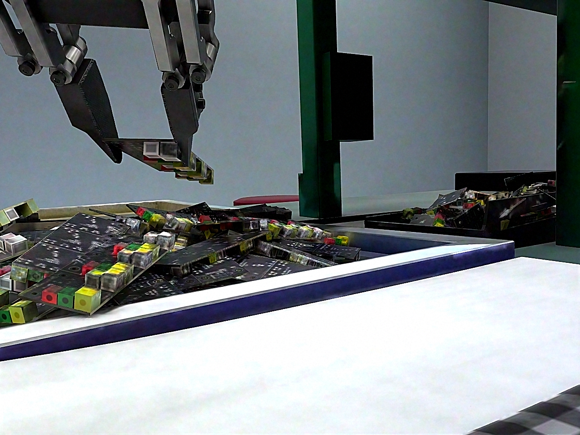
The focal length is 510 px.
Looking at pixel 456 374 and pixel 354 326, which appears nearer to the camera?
pixel 456 374

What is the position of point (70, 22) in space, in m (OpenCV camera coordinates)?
(-0.089, -0.079, 0.208)

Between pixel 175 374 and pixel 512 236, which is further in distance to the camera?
pixel 512 236

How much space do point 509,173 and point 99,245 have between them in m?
1.224

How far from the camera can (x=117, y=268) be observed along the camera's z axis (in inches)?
11.03

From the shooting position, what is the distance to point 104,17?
204 mm

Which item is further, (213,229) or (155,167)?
(213,229)

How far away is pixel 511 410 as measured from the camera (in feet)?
0.539

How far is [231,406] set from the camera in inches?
6.83

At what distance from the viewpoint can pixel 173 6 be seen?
198 millimetres

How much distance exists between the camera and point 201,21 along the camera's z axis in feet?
0.731

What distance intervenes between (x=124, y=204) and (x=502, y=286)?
2.838 ft

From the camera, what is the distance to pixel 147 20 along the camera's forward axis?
19.7 centimetres

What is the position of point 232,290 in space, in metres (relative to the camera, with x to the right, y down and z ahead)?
(-0.032, 0.041, 0.291)

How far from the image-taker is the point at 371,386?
0.185 metres

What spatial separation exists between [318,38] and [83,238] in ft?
1.901

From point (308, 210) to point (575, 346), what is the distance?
25.50 inches
